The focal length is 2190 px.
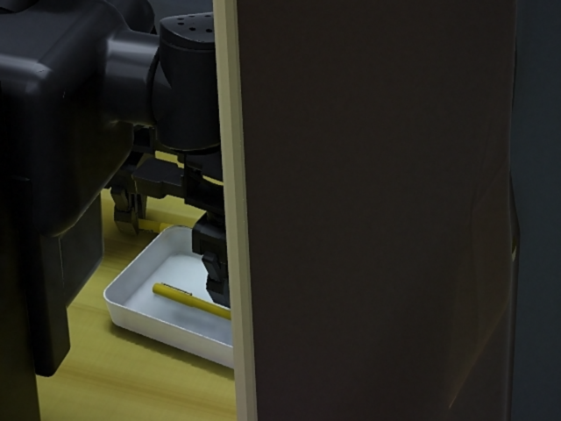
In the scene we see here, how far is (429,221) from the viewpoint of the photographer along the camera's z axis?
257.1cm

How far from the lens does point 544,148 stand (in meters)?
2.962

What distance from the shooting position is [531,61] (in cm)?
291.0

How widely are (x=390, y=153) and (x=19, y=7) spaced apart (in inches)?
17.13

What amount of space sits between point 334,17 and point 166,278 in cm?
90.5

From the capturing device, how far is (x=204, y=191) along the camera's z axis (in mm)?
2769

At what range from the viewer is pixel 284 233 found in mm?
2132

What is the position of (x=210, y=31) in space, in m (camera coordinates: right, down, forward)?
(-0.075, -0.192, 2.339)

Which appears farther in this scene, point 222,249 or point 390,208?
point 222,249

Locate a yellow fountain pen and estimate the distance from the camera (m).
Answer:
(206,305), 2.883 m

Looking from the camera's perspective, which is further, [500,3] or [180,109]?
[500,3]

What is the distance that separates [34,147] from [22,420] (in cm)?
36.1

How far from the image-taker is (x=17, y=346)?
2.442 meters

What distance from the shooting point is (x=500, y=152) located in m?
2.781

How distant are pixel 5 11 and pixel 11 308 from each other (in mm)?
325

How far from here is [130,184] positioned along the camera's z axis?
9.634ft

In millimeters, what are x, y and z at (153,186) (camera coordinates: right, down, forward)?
(-161, -31, 2779)

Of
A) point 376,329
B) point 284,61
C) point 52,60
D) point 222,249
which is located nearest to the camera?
point 284,61
